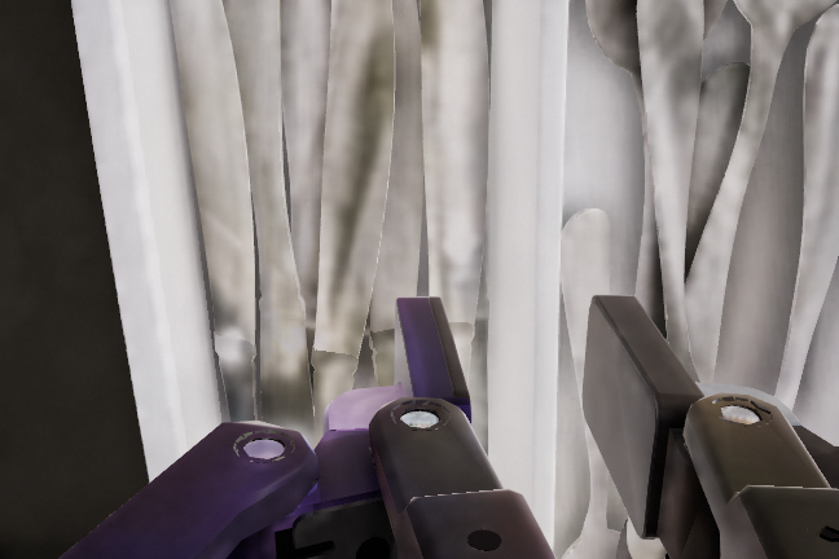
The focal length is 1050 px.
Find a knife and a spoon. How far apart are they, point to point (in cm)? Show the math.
Knife: pixel (365, 70), depth ≈ 24.8 cm
Spoon: pixel (673, 105), depth ≈ 25.7 cm
Difference across the image ≈ 7.6 cm
Depth difference = 25.7 − 24.8 = 0.9 cm
Straight-line distance = √(difference across the image² + depth difference²) = √(7.6² + 0.9²) = 7.7 cm
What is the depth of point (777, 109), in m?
0.270
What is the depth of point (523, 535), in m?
0.096
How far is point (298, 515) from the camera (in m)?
0.117
